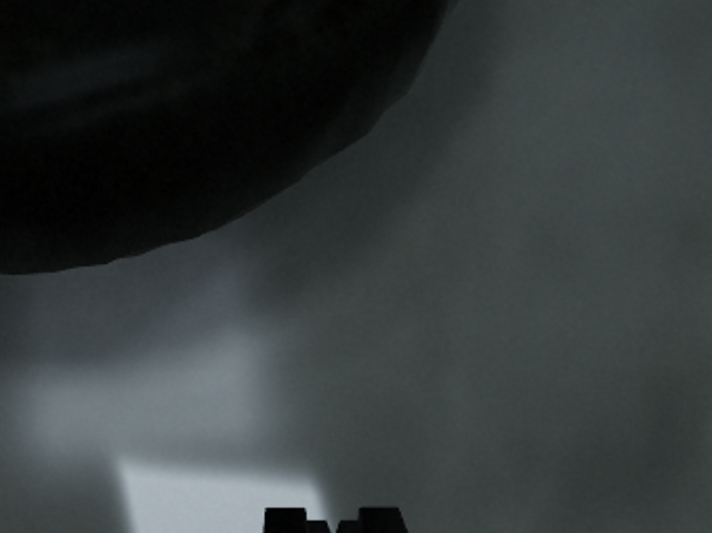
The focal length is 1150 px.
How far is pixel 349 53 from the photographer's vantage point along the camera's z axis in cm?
18.9

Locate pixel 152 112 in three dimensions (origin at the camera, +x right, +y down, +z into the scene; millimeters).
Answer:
(-31, -23, 174)

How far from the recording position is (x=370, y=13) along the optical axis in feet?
0.62

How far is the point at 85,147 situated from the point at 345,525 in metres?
0.09

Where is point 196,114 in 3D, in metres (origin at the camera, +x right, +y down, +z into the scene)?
(-0.025, -0.023, 0.177)

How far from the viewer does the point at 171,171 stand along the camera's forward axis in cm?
18.1

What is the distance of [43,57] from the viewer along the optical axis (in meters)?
0.17

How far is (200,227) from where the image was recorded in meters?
0.21

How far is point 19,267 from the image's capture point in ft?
0.67

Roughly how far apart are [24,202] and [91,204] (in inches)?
0.41

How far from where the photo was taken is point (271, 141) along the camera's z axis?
191 millimetres

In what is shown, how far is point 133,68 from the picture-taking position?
0.569 feet

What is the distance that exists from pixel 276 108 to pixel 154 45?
0.071ft

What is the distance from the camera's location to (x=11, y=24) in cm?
17.6

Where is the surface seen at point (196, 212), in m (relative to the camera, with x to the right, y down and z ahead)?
(-0.028, -0.009, 0.199)
